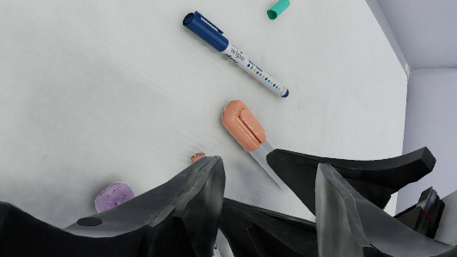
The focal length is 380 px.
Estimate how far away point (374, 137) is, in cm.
62.8
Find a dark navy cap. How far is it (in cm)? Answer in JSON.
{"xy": [205, 32], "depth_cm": 28.3}
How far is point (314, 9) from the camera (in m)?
0.458
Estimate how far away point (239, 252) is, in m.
0.231
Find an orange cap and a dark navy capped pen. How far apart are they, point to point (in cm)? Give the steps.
Orange cap: pixel (241, 116), depth ~ 30.6 cm
Dark navy capped pen: pixel (270, 82), depth ~ 35.6 cm
Difference across the image ~ 4.0 cm
Depth difference = 35.6 - 30.6 = 5.0 cm
Distance = sqrt(difference across the image**2 + depth difference**2) = sqrt(4.0**2 + 5.0**2) = 6.4 cm
